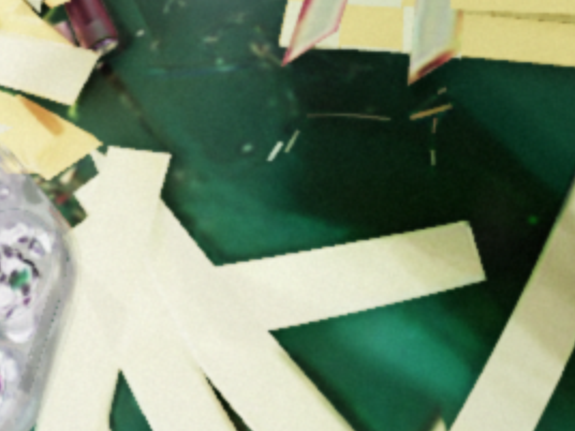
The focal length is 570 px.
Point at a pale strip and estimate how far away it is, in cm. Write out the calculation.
Location: (219, 346)
Edges: (204, 370), (260, 323)
Size in pixels = √((260 - 204)² + (370 - 323)²) = 73 px
Real size ≈ 1.8 cm
Distance from the camera = focal length · real size / size in pixels = 570 · 1.8 / 73 = 14.1 cm
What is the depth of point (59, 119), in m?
0.172
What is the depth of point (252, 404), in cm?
12.8
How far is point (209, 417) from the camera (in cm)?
12.6
